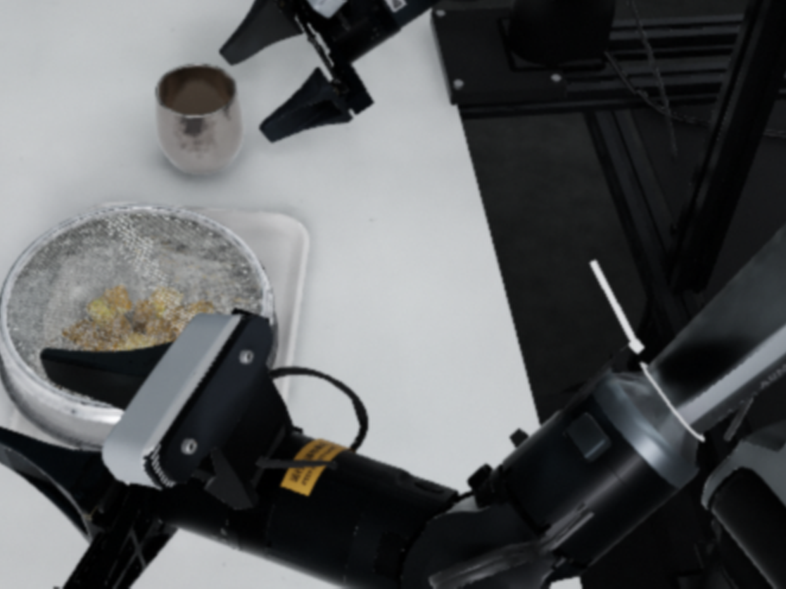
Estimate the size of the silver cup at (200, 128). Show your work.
Actual span ≈ 9.4 cm
Edges: (200, 63), (200, 174)
Span in pixels = 174 - 63 = 111 px
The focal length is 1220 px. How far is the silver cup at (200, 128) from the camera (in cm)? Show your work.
Distance = focal length * actual span / span in pixels = 1220 * 9.4 / 111 = 103.3 cm
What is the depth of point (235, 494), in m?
0.51
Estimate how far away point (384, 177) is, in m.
1.08
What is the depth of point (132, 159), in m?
1.07
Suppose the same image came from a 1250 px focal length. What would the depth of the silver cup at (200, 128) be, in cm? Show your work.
Distance = focal length * actual span / span in pixels = 1250 * 9.4 / 111 = 105.9 cm
